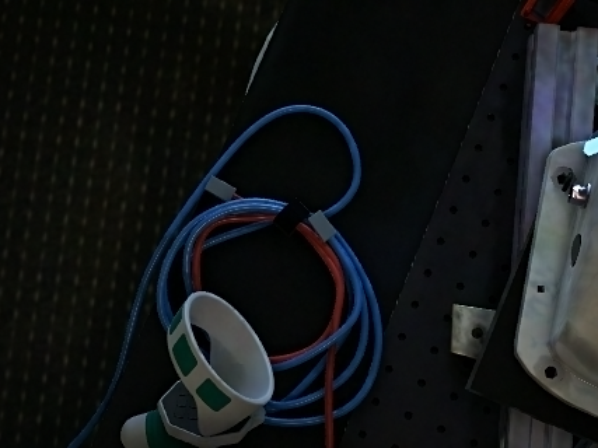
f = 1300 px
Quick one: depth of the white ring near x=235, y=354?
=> Approx. 0.93 meters.
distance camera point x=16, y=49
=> Approx. 1.68 meters.
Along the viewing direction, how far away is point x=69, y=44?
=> Approx. 1.69 meters.
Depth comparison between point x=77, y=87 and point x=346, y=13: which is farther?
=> Point x=77, y=87.
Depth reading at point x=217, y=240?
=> Approx. 0.95 meters.
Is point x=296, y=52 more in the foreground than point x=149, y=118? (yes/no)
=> Yes.
